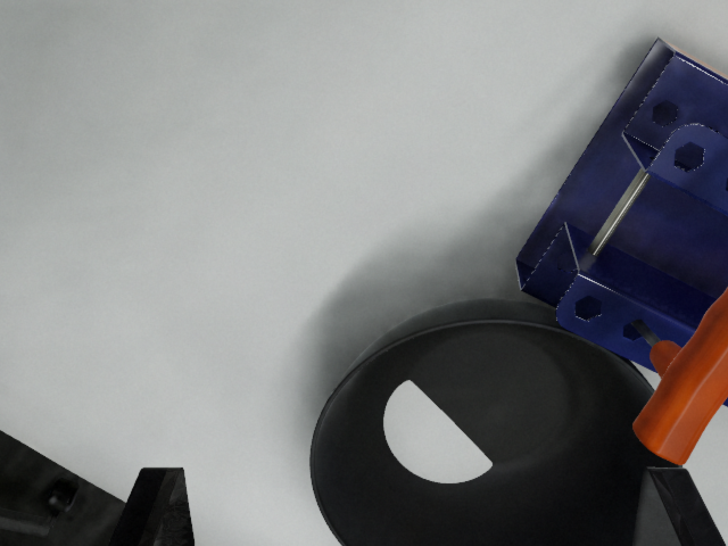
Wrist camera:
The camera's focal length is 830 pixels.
Pick the nearer of the spot at <213, 436> and the spot at <455, 110>. The spot at <455, 110> is closer to the camera.
Which of the two, the spot at <719, 336> or the spot at <261, 377>, is further from the camera? The spot at <261, 377>, it's more distant.
Would the spot at <172, 317> be farther from the viewpoint than the spot at <725, 141>? Return a boolean. True
